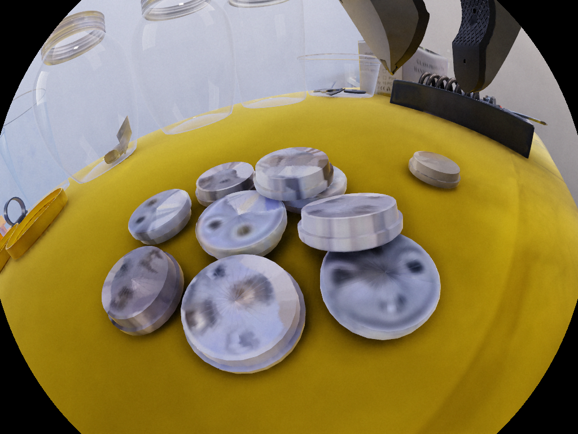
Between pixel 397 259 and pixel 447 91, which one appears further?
pixel 447 91

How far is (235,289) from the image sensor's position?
0.037 metres

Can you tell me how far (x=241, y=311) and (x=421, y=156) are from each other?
0.091 m

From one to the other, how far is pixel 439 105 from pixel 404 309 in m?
0.250

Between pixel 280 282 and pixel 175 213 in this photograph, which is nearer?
pixel 280 282

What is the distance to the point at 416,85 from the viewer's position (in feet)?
0.595

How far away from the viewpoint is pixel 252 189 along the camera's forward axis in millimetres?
73

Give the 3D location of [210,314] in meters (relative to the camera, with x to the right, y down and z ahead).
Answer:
(-0.014, 0.018, 0.033)

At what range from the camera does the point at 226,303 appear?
35 mm

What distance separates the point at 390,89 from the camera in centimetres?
27.0

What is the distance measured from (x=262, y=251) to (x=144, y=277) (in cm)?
3.0

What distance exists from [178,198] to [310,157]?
0.157 feet

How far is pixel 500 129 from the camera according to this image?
114mm

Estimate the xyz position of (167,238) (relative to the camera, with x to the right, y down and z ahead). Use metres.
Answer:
(-0.039, 0.007, 0.059)

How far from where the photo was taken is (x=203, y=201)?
6.9 cm

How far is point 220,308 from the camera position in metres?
0.034

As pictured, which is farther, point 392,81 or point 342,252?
point 392,81
